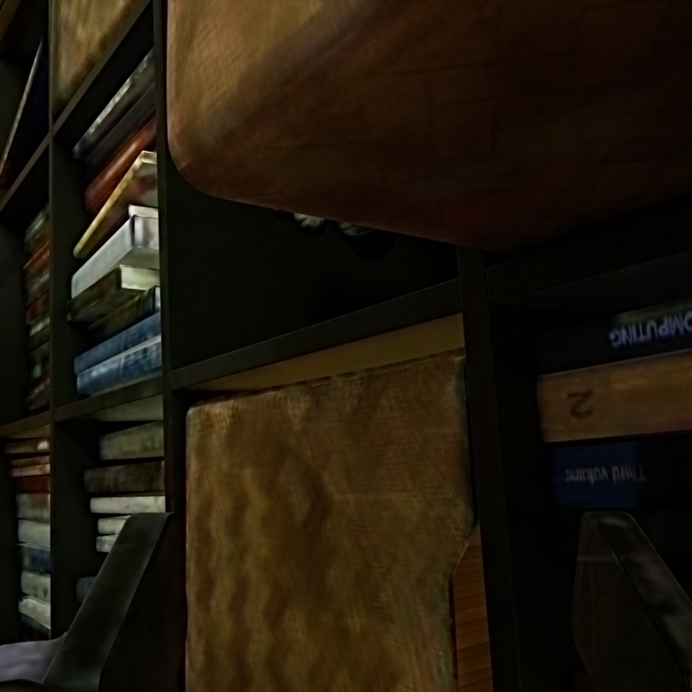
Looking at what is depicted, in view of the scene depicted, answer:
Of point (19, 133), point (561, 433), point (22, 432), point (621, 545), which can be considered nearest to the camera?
point (621, 545)

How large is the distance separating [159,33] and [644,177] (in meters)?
0.532

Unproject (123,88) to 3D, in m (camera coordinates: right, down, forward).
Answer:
(-0.232, -0.269, 0.794)

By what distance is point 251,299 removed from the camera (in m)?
0.665

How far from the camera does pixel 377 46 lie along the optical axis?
0.168 m

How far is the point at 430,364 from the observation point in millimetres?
373

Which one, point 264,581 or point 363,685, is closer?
point 363,685

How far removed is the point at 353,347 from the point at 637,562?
1.101ft

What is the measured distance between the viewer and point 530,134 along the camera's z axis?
20.9 centimetres

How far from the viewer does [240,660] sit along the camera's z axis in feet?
1.667

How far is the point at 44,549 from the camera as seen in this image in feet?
3.433

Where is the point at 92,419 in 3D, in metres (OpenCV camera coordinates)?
(-0.290, 0.084, 0.873)

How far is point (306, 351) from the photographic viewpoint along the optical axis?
44.6 cm

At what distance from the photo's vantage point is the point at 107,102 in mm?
862

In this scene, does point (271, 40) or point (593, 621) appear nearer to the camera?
point (593, 621)

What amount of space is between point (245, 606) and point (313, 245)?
0.338 m

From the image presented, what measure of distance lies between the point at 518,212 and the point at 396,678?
9.48 inches
